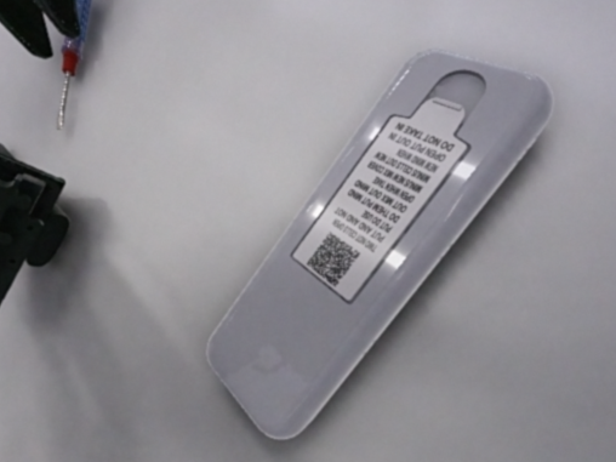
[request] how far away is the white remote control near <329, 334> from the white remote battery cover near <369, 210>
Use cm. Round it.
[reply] 4 cm
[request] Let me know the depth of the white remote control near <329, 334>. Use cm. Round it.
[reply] 8 cm
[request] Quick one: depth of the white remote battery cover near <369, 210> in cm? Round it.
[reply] 9 cm
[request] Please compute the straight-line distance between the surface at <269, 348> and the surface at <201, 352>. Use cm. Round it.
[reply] 5 cm
